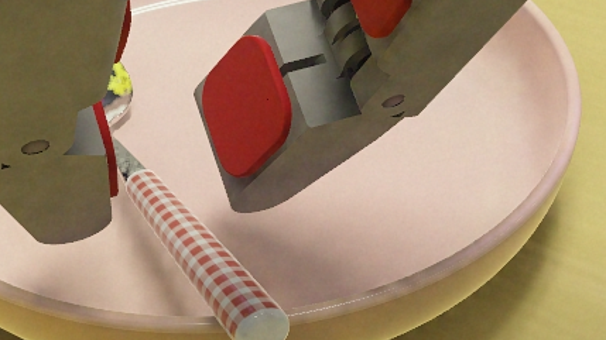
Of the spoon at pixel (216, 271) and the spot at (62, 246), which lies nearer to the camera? The spoon at pixel (216, 271).
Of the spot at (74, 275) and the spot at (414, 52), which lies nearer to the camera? The spot at (414, 52).
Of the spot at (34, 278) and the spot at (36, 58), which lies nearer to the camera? The spot at (36, 58).
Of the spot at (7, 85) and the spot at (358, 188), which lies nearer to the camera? The spot at (7, 85).
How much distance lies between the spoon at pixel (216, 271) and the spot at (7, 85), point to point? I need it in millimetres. ~78 mm.
